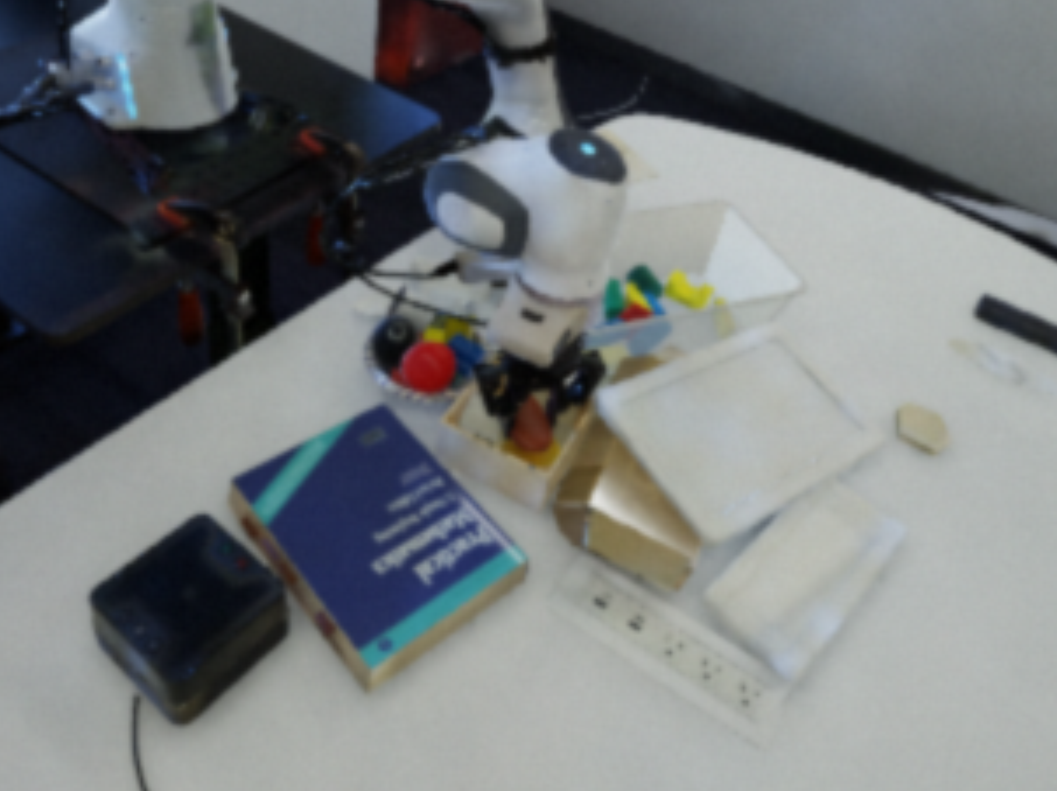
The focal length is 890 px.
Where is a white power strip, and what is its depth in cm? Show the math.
Position in the image: (614, 603)
Edges: (561, 574), (779, 718)
Size in the image = √((779 − 561)² + (718 − 574)²) = 261 px
Physical size ≈ 23.6 cm
Depth = focal length × physical size ÷ size in the image = 890 × 23.6 ÷ 261 = 80.5 cm
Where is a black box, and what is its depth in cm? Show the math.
Position in the image: (155, 610)
Edges: (138, 557), (244, 673)
Size in the image = √((244 − 138)² + (673 − 557)²) = 157 px
Physical size ≈ 13.4 cm
Depth = focal length × physical size ÷ size in the image = 890 × 13.4 ÷ 157 = 76.0 cm
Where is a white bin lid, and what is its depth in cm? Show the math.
Position in the image: (729, 463)
Edges: (696, 351), (790, 503)
Size in the image = √((790 − 696)² + (503 − 351)²) = 179 px
Physical size ≈ 20.8 cm
Depth = focal length × physical size ÷ size in the image = 890 × 20.8 ÷ 179 = 103.4 cm
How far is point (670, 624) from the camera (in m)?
0.869
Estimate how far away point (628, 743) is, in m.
0.776
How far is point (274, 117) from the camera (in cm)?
114.6
